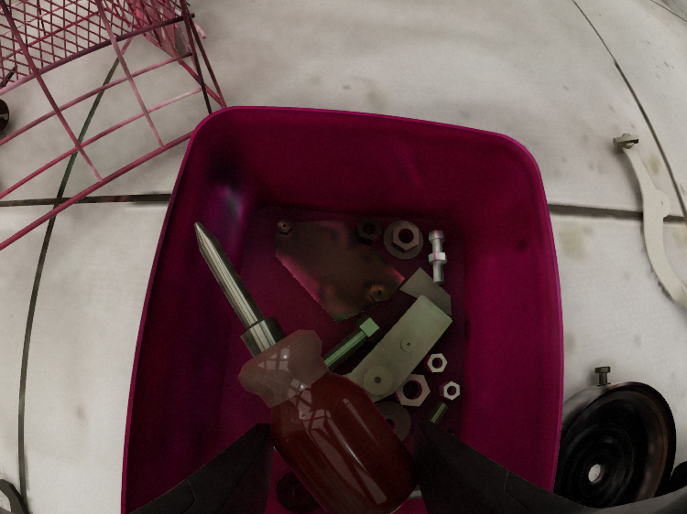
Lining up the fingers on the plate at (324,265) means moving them 0.2in to the left and 1.4in up.
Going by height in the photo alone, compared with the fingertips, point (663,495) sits lower.
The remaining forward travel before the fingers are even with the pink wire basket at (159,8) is 5.8in.
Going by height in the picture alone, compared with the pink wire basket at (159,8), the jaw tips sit lower.
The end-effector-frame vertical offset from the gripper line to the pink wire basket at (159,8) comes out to 8.6in up.
